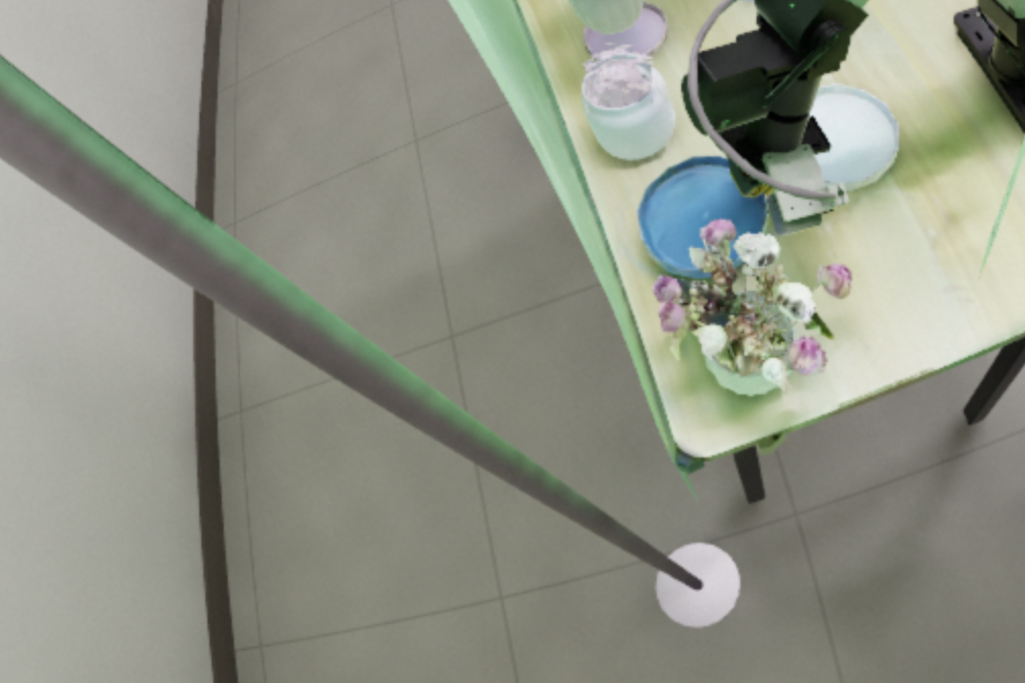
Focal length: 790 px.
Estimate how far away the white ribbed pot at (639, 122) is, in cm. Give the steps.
Physical size ≈ 9.8 cm
Edge pixels: (586, 116), (667, 89)
Apparent size = sqrt((667 - 586)^2 + (116 - 89)^2) = 85 px
Distance = focal length * physical size / apparent size = 790 * 9.8 / 85 = 91.1 cm
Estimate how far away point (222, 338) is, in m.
2.09
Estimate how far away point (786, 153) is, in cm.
69.5
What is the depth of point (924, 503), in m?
1.28
